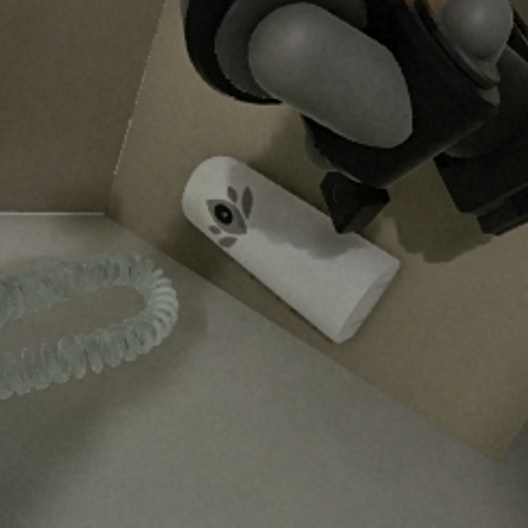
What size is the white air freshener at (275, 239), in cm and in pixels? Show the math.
Actual span ≈ 19.6 cm
Opposite edges: (189, 182), (373, 304)
Apparent span = √((373 - 189)² + (304 - 182)²) = 221 px
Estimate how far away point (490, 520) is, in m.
0.288
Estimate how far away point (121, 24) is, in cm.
48.0
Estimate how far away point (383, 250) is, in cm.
39.1
